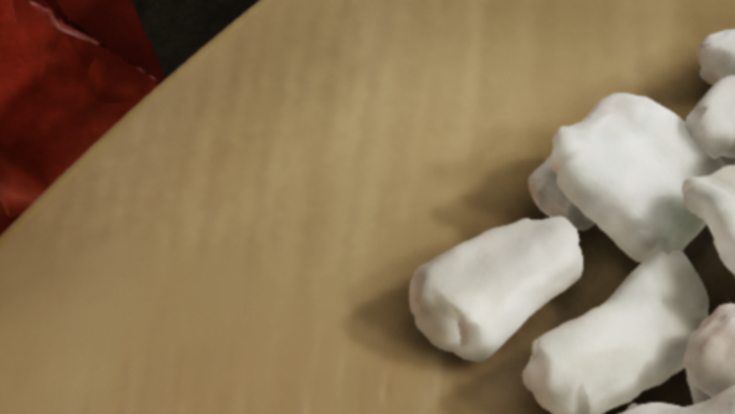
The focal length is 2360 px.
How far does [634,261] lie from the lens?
1.173ft

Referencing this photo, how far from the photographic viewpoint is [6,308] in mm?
365

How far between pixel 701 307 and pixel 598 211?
24mm

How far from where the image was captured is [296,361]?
35.2 cm

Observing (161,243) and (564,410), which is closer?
(564,410)

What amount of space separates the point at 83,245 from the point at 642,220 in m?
0.089

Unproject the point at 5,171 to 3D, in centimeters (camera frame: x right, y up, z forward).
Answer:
(-7.0, 0.7, 46.0)

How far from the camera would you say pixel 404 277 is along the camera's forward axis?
0.360 m

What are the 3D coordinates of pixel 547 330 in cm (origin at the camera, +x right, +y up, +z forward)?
(2.7, -1.8, 35.0)

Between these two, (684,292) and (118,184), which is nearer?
(684,292)

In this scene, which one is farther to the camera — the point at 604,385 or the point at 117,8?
the point at 117,8

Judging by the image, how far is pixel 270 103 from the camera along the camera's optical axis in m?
0.390

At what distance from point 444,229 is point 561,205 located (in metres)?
0.019

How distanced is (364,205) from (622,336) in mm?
56

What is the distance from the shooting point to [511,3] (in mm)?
400

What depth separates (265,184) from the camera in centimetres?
37.7

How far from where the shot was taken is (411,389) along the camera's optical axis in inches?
13.60

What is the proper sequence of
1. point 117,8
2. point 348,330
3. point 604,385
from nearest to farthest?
point 604,385 < point 348,330 < point 117,8

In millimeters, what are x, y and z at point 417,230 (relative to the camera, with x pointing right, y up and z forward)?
(8, -4, 367)

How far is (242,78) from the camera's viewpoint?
15.54 inches

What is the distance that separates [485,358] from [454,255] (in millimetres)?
16

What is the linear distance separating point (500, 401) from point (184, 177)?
0.230ft

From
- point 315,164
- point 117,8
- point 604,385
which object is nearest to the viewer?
point 604,385
